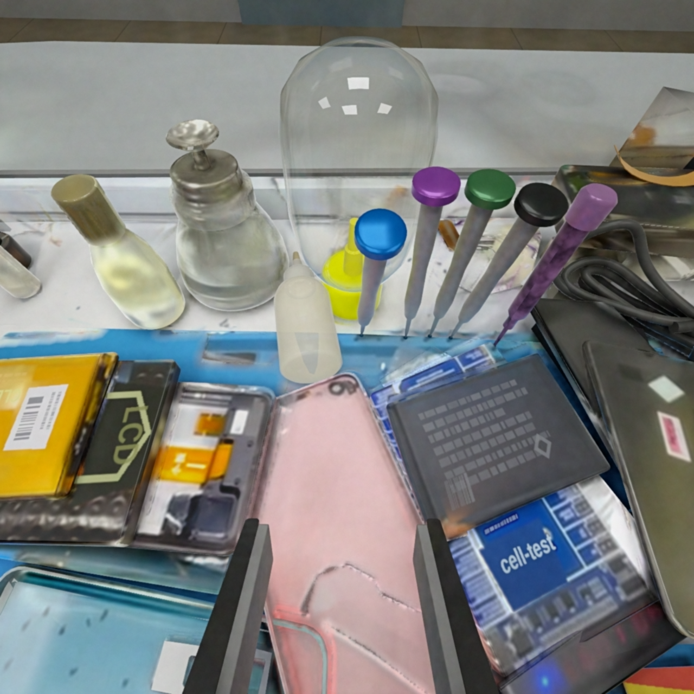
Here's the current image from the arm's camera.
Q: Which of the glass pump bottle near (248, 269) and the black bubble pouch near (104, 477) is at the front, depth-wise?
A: The black bubble pouch.
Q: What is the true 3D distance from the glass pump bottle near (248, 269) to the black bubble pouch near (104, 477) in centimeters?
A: 13.4 cm.
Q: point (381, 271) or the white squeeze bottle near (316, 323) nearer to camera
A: Point (381, 271).
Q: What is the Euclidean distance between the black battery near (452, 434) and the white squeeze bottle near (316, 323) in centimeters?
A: 9.4 cm.
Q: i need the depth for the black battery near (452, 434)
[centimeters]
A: 18.2 cm.
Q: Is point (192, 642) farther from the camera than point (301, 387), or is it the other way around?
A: Point (301, 387).
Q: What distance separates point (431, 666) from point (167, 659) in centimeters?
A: 12.5 cm.
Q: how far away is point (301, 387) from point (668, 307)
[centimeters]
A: 23.8 cm.
